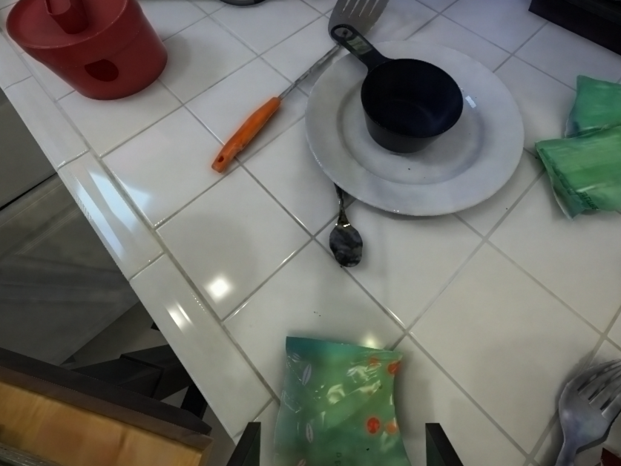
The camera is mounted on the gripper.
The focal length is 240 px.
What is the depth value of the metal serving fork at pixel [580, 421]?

15.5 cm

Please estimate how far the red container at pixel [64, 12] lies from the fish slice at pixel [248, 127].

18.7 cm

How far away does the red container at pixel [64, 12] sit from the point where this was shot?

24.0 cm

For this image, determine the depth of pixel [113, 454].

31.2 cm

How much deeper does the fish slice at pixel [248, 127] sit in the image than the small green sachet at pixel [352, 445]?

9.3 cm

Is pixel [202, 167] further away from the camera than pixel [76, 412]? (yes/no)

no

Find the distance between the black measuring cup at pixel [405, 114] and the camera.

23.8 cm

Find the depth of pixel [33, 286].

72.7 cm

